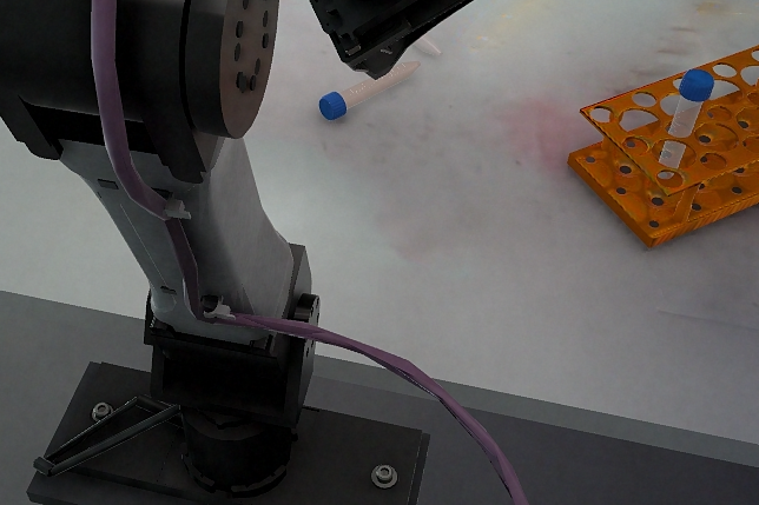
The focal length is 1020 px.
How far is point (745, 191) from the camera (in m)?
0.757
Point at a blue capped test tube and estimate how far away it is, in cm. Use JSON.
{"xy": [401, 68], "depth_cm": 85.9}
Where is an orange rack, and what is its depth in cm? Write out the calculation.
Pixel: (645, 171)
Edge pixels: (655, 82), (706, 224)
Apparent size = √((706 - 655)² + (224 - 82)²) = 151 px
Physical size ≈ 11.4 cm
Depth = focal length × physical size / apparent size = 1020 × 11.4 / 151 = 77.0 cm
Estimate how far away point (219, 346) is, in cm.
50.7
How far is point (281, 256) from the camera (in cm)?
49.8
